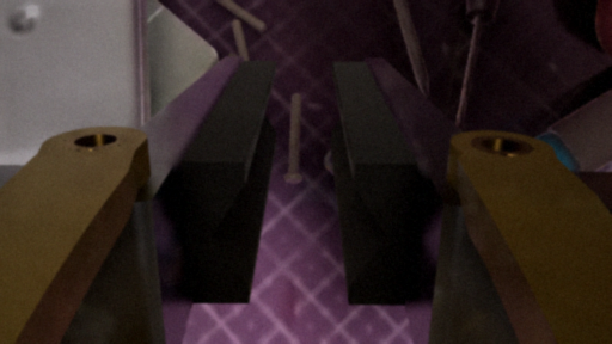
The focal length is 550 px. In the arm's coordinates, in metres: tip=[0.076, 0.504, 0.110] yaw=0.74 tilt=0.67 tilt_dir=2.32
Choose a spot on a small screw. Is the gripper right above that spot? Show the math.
Small screw: at (295, 120)
Going straight down, the gripper lands at: (304, 127)
Error right in the image ~ -0.002 m
Error up in the image ~ 0.001 m
Image right, in the arm's axes = (cos(yaw), sin(yaw)) = (cos(0.74), sin(0.74)) = (0.738, 0.674)
Image up, in the arm's axes = (-sin(yaw), cos(yaw)) = (-0.674, 0.738)
Move = error right * image right + error up * image up = -0.002 * (0.738, 0.674) + 0.001 * (-0.674, 0.738) = (-0.002, -0.001) m
Target = tip + move = (0.076, 0.504) + (-0.002, -0.001) = (0.074, 0.503) m
Length of the move = sqrt((-0.002)**2 + (-0.001)**2) = 0.002 m
Lined up (within 0.02 m)? 0.002 < 0.02, so yes
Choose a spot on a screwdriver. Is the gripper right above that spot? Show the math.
Screwdriver: at (475, 12)
Going straight down, the gripper lands at: (304, 127)
Error right in the image ~ 0.045 m
Error up in the image ~ 0.030 m
Image right, in the arm's axes = (cos(yaw), sin(yaw)) = (cos(0.74), sin(0.74)) = (0.738, 0.674)
Image up, in the arm's axes = (-sin(yaw), cos(yaw)) = (-0.674, 0.738)
Move = error right * image right + error up * image up = 0.045 * (0.738, 0.674) + 0.030 * (-0.674, 0.738) = (0.013, 0.052) m
Target = tip + move = (0.076, 0.504) + (0.013, 0.052) = (0.089, 0.556) m
Length of the move = sqrt(0.013**2 + 0.052**2) = 0.054 m
Lined up (within 0.02 m)? 0.054 >= 0.02, so no
